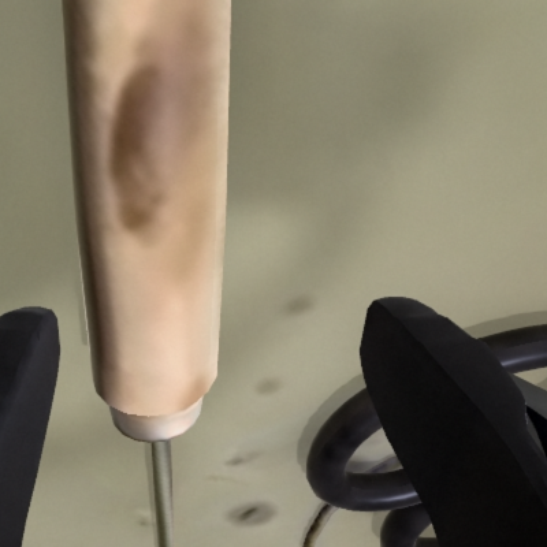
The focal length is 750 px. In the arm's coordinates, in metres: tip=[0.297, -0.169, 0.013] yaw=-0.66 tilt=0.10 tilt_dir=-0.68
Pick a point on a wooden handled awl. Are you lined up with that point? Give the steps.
Wooden handled awl: pixel (163, 252)
Going straight down, the gripper lands at: (187, 227)
Error right in the picture ~ -0.003 m
Error up in the picture ~ -0.004 m
Picture right, in the arm's axes = (cos(yaw), sin(yaw)) = (cos(-0.66), sin(-0.66)) = (0.790, -0.613)
Picture up, in the arm's axes = (-sin(yaw), cos(yaw)) = (0.613, 0.790)
Move = error right * picture right + error up * picture up = -0.003 * (0.790, -0.613) + (-0.004) * (0.613, 0.790) = (-0.005, -0.001) m
New position = tip + move = (0.297, -0.169) + (-0.005, -0.001) = (0.292, -0.170) m
Distance to move = sqrt((-0.005)**2 + (-0.001)**2) = 0.005 m
Lined up (within 0.02 m)? 0.005 < 0.02, so yes
